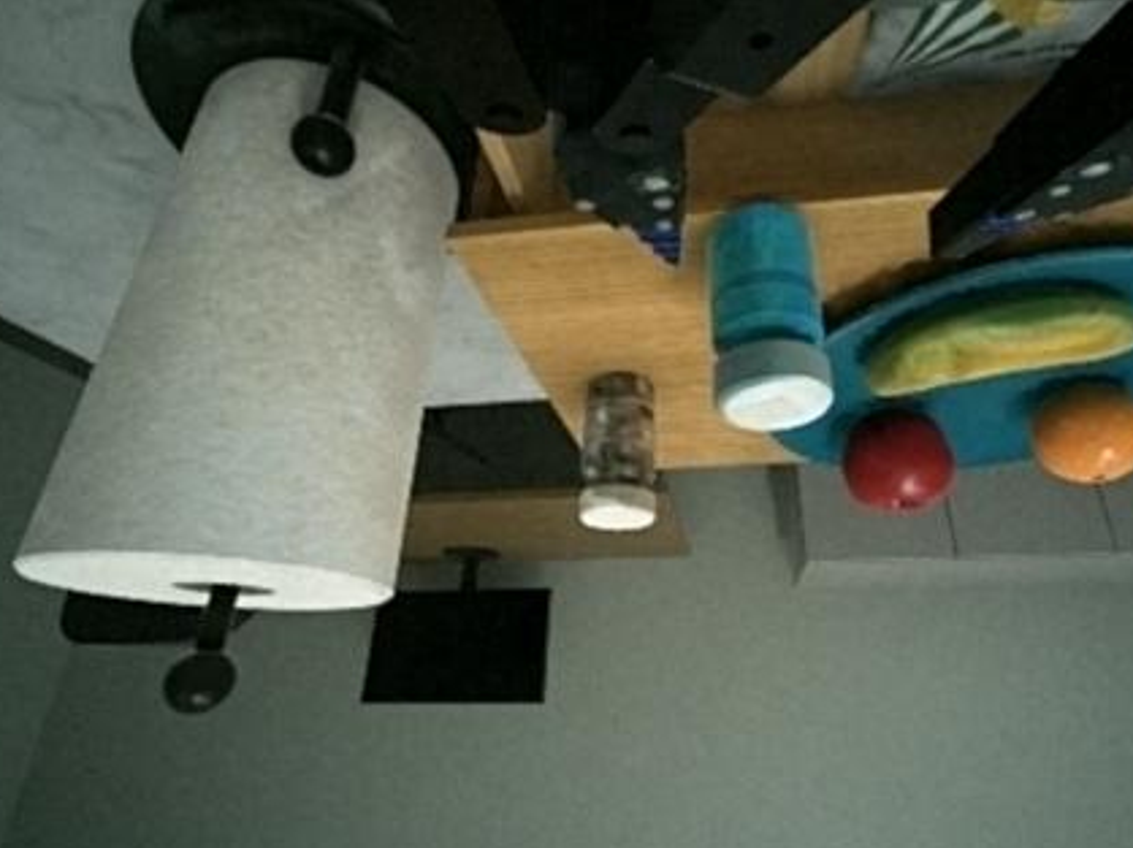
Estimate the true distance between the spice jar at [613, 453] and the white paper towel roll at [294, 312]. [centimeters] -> 17.0
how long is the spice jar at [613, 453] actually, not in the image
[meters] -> 0.069
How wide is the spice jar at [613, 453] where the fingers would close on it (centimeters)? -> 4.3
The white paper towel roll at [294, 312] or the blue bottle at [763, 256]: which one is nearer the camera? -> blue bottle
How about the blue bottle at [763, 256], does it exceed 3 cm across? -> yes
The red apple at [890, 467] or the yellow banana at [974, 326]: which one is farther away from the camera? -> red apple
